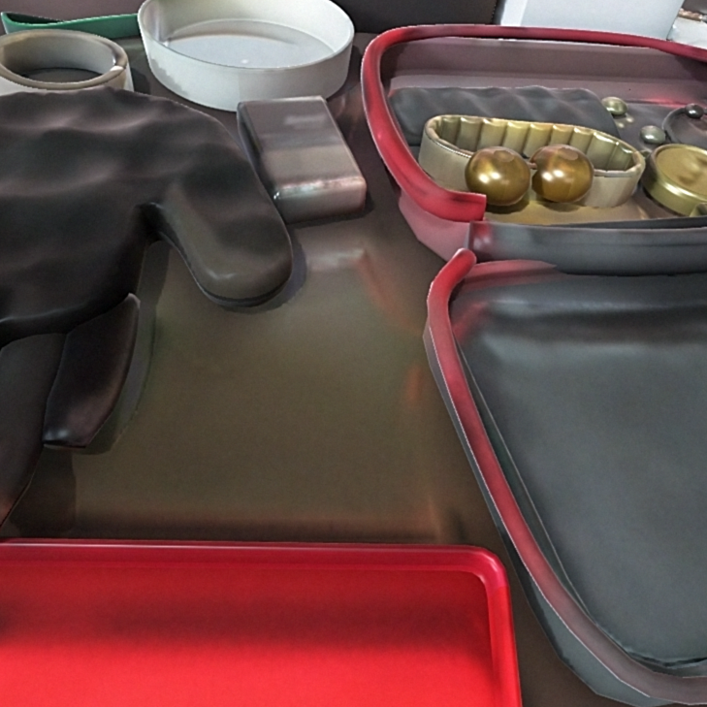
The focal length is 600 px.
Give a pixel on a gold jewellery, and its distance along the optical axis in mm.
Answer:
(482, 167), 207 mm

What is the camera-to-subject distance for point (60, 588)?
134mm

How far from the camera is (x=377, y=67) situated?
24.0 cm

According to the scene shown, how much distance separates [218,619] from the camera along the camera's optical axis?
0.433 feet

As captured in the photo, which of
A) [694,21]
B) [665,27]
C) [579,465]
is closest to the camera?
[579,465]

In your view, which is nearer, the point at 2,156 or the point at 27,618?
the point at 27,618

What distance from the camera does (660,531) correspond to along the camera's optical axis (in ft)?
0.462

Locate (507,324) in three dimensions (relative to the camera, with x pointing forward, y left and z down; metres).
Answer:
(0.178, -0.046, -0.009)

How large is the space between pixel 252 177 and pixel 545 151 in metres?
0.107

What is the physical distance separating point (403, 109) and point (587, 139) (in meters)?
0.078

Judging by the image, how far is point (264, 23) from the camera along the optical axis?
30.6 centimetres

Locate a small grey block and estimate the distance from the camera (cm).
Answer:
[312, 158], 21.3 cm

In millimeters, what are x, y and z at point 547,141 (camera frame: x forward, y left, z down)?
(238, -80, -88)

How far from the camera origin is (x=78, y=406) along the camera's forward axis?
0.150m

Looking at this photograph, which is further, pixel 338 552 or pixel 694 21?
pixel 694 21

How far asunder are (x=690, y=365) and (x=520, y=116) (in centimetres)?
14.0

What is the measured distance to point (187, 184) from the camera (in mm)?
192

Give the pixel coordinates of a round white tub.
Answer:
(203,37)

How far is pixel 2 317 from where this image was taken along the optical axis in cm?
15.6

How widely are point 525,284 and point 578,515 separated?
0.076 metres
